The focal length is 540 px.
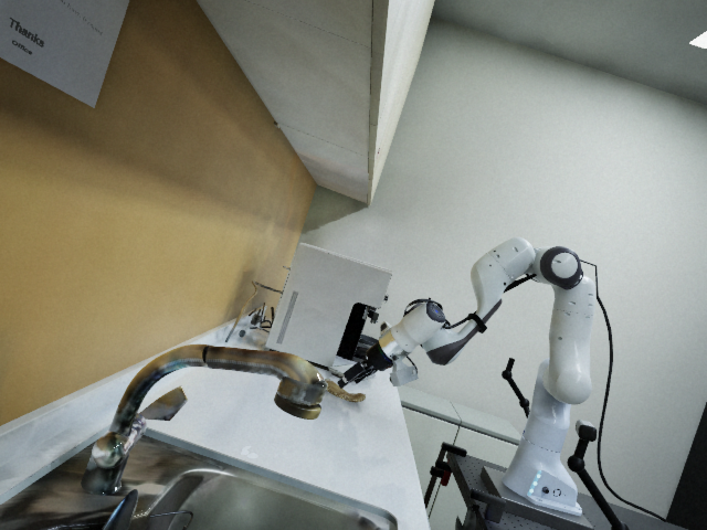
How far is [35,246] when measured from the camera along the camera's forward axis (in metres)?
0.640

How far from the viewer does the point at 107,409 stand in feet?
3.147

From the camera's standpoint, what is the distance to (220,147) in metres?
1.171

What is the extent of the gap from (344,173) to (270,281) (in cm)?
63.2

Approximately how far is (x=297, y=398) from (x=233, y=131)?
759 mm

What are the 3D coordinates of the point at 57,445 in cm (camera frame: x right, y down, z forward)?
(-42.9, 26.2, 78.3)

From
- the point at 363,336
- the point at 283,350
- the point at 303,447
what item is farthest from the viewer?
the point at 363,336

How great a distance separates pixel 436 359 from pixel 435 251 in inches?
58.58

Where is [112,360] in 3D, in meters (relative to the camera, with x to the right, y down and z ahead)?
(-0.436, 0.172, 0.973)

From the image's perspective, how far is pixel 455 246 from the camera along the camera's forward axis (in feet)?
9.540

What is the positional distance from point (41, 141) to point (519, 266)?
1210 mm

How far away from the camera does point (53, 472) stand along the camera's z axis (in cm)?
74.3

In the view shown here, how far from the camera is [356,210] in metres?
2.917

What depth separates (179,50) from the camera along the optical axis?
2.741 ft

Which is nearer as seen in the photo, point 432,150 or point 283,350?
point 283,350

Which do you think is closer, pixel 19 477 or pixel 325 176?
pixel 19 477

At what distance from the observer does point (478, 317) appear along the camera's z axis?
1482 mm
